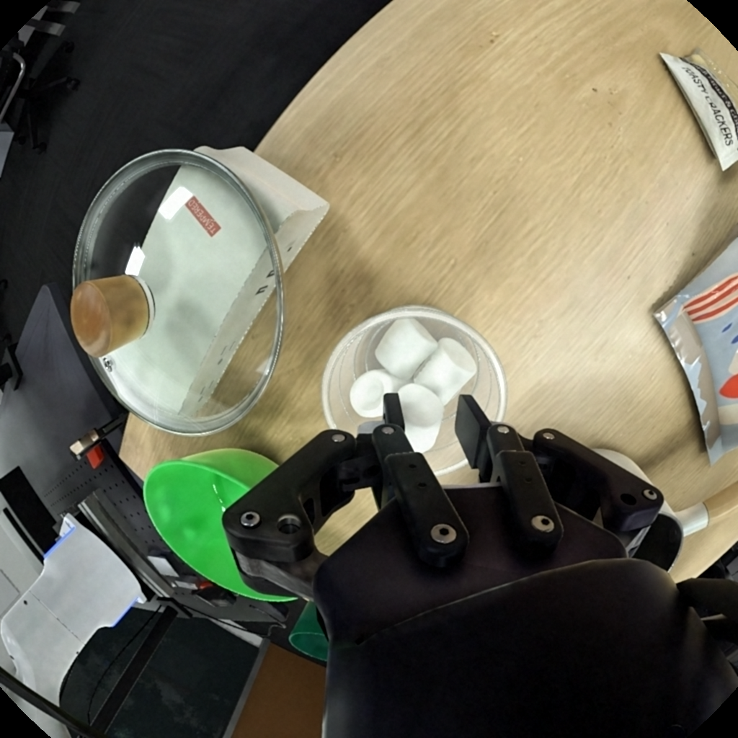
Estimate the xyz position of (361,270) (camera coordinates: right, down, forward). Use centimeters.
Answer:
(-0.5, -6.1, 20.3)

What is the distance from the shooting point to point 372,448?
0.120m

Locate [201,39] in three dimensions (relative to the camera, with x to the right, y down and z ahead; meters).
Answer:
(-0.613, -1.204, 0.688)

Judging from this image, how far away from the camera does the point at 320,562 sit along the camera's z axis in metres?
0.073

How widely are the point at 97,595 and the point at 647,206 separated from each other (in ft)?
2.317

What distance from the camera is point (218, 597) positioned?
32.9 cm

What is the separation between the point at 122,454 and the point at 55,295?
0.228 meters

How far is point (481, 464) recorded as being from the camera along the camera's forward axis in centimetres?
12.8

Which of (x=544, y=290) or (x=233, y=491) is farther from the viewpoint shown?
(x=233, y=491)

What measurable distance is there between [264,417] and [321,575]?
0.202 meters

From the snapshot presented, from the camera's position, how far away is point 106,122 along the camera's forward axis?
834mm

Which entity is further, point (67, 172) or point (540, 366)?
point (67, 172)

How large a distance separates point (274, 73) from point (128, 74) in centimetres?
77.4

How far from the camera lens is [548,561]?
6.3cm

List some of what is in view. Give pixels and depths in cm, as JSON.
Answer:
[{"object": "glass pot lid", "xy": [161, 279], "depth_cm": 13.5}]

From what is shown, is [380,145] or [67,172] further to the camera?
[67,172]

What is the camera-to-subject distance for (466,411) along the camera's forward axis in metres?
0.151

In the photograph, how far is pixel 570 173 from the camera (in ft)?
0.519
